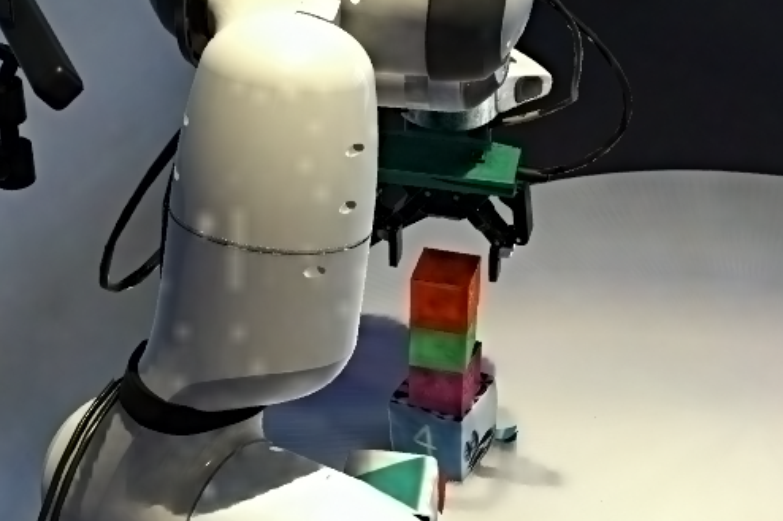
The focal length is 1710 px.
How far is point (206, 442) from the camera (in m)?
0.955
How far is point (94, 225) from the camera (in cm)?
236.1
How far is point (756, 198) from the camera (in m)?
2.077
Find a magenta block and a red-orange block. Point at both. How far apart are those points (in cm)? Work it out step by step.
Magenta block: pixel (427, 384), depth ~ 162.8 cm
Red-orange block: pixel (458, 277), depth ~ 154.6 cm
Gap in the image plane ~ 10.5 cm
Depth gap = 162.8 - 154.6 = 8.2 cm
Straight-line distance = sqrt(gap in the image plane**2 + depth gap**2) = sqrt(10.5**2 + 8.2**2) = 13.3 cm
